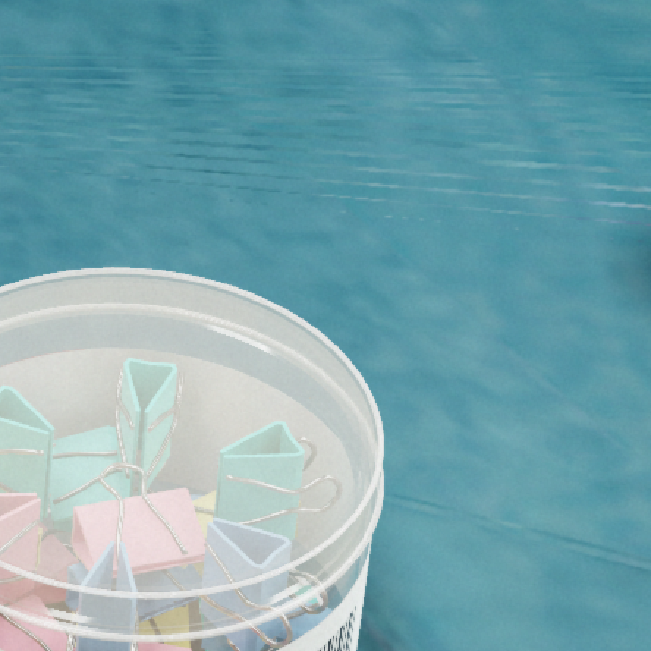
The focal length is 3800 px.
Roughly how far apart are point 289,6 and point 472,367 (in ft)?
0.49

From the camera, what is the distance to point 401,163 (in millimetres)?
944

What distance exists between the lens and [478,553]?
836 mm

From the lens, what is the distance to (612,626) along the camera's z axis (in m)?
0.82

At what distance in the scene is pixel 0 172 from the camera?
92.6 centimetres

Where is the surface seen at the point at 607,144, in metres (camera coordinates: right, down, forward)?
(0.071, -0.045, 0.959)

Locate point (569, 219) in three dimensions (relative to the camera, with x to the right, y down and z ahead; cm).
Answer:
(6.0, -2.6, 93.3)

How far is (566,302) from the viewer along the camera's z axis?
90.7 centimetres

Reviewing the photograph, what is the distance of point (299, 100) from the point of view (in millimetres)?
961

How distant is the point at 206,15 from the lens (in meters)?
0.99

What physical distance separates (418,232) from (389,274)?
0.062 ft

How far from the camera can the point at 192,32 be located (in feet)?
3.21

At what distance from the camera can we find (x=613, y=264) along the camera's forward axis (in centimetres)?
92.1

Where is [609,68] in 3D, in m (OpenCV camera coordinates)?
(0.073, -0.066, 0.984)
